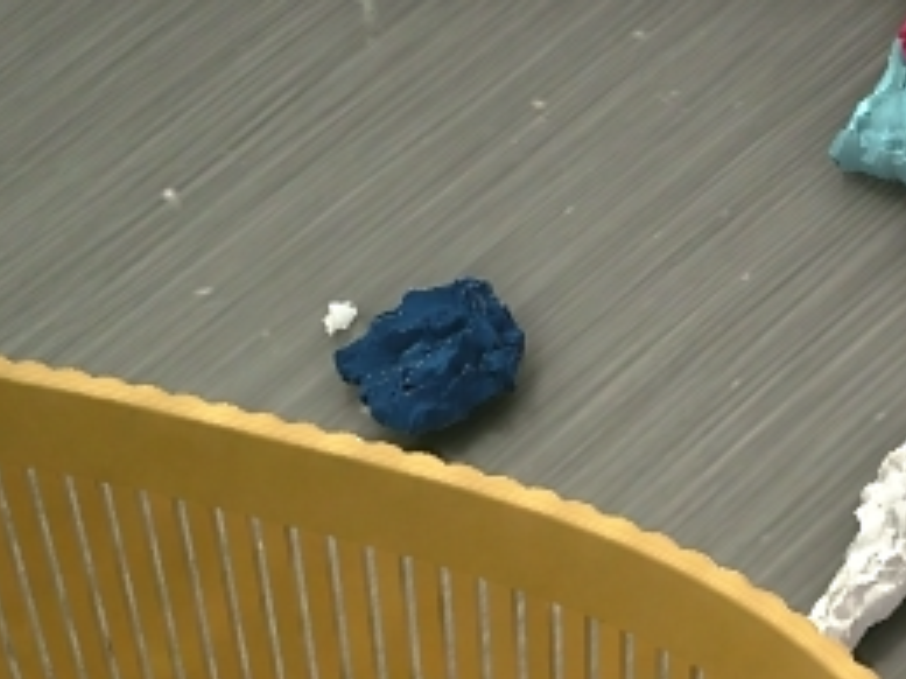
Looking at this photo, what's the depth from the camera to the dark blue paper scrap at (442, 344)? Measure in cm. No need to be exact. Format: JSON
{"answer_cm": 84}
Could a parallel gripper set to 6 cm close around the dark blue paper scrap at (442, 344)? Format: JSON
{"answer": true}
